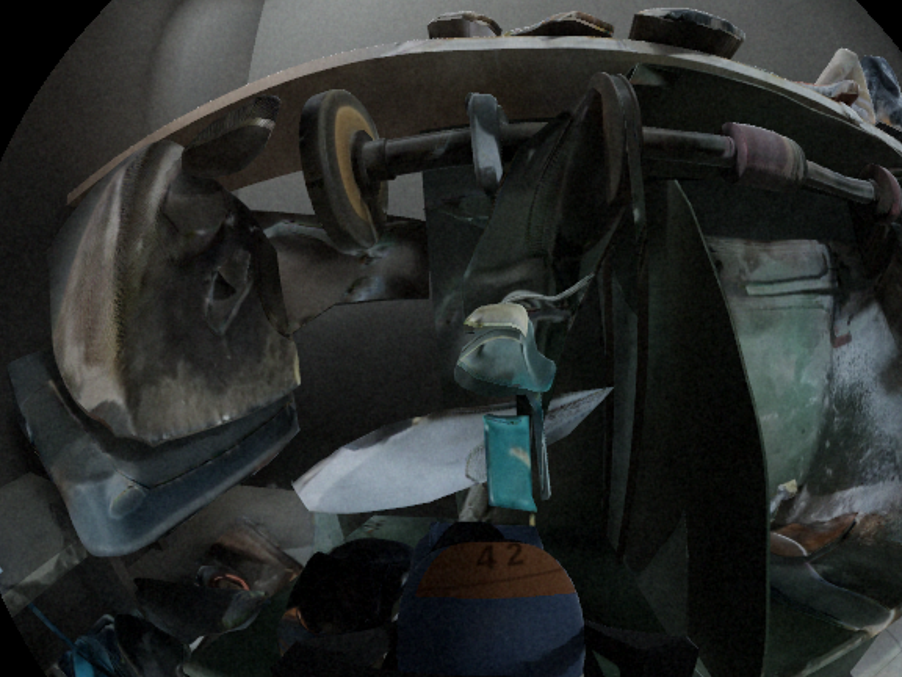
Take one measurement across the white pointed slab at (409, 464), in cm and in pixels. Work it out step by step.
Physical size ≈ 13.0 cm
Opposite edges: (397, 421), (420, 502)
Size in the image = sqrt((420 - 397)^2 + (502 - 421)^2) = 84 px
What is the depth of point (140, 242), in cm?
17.2
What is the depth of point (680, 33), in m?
0.24
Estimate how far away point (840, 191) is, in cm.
26.8
